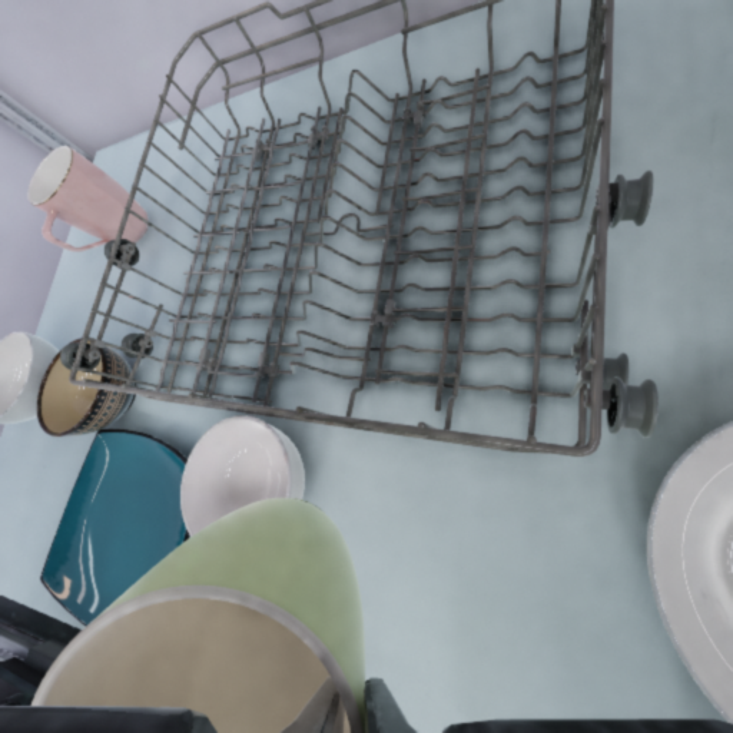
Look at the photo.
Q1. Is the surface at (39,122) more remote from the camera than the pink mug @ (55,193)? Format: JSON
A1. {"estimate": true}

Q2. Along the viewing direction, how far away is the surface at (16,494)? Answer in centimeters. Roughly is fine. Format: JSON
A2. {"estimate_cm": 48}

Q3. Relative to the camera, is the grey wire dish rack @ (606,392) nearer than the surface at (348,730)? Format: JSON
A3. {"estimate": false}

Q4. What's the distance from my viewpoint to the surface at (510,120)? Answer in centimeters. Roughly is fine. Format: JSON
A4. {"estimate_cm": 34}

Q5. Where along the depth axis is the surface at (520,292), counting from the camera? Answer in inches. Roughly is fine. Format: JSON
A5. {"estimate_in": 12}

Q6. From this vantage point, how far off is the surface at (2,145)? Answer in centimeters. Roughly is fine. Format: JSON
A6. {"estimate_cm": 58}

